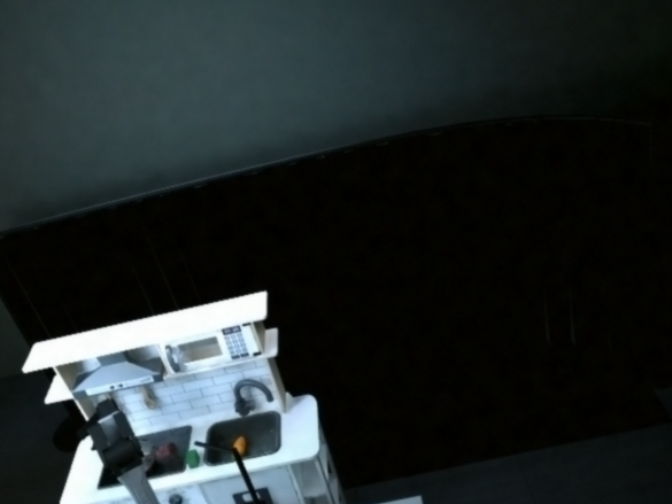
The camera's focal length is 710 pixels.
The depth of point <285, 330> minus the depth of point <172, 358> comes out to 108 cm.
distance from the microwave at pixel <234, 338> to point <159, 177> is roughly 142 cm
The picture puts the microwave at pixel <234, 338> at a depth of 201 cm.
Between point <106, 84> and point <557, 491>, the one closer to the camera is point <557, 491>.
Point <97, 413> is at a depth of 203 cm.
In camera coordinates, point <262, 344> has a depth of 205 cm.
